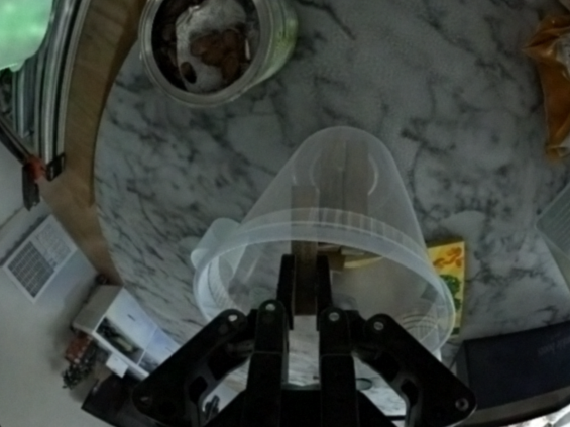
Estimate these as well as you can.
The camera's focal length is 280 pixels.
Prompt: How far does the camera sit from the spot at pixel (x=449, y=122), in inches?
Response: 6.6 in

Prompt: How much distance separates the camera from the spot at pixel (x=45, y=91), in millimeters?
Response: 224 mm

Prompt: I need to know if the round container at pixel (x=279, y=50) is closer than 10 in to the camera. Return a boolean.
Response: true

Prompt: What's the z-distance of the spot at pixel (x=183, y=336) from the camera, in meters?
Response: 0.540 m

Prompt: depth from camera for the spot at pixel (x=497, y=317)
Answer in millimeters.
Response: 280 mm

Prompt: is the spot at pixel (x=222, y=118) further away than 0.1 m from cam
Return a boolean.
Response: true

